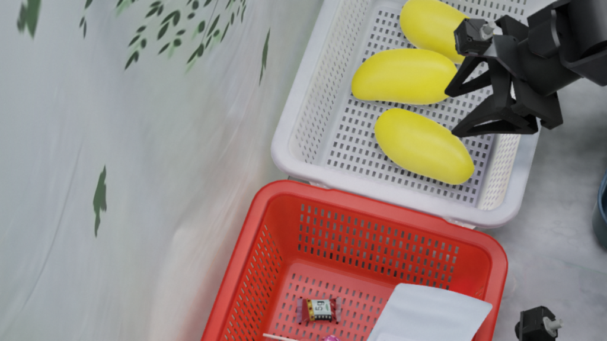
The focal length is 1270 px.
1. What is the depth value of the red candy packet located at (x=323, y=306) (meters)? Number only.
1.35
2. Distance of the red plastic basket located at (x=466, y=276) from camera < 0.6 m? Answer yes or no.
no
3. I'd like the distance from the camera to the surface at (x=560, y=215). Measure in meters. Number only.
1.41
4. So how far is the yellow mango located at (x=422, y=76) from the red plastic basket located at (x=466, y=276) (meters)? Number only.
0.25
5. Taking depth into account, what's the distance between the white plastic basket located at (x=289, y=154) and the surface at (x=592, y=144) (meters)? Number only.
0.37
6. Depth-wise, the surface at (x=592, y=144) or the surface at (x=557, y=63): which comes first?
surface at (x=557, y=63)
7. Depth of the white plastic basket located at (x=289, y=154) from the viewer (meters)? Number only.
1.33
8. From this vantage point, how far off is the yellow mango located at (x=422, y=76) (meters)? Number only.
1.43
